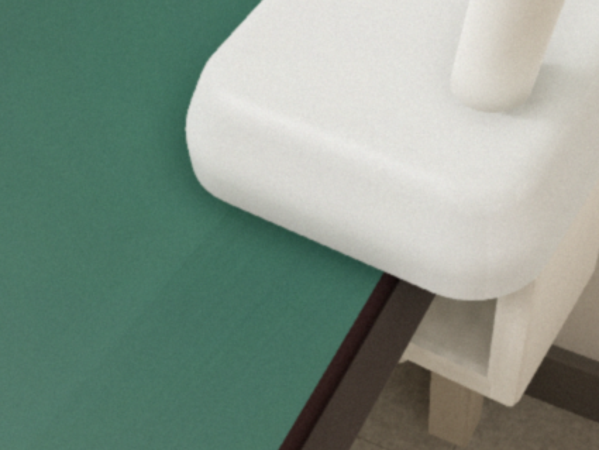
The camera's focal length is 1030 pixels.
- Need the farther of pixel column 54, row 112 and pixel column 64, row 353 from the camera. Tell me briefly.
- Pixel column 54, row 112, by depth.
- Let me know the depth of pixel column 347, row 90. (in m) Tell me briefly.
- I'd estimate 0.186m.
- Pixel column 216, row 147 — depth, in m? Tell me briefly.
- 0.193m from the camera.
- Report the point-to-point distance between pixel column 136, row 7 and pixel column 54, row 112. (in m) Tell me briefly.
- It comes to 0.035m.
